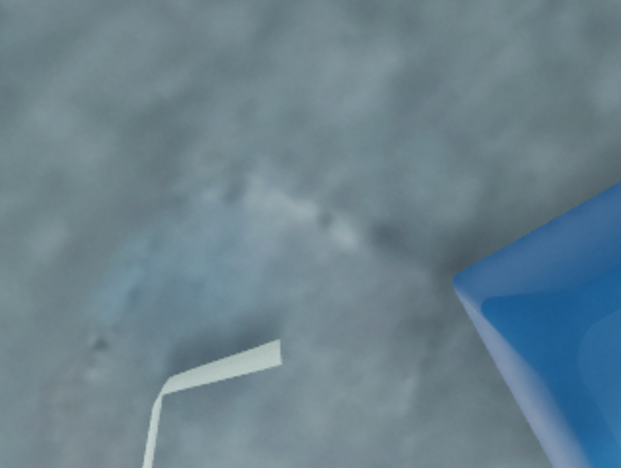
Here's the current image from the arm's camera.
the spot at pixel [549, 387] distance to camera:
7.1 inches
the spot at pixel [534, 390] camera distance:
7.5 inches
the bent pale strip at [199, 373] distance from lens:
8.9 inches
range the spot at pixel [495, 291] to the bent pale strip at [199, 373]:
2.8 inches
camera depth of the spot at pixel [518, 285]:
7.6 inches
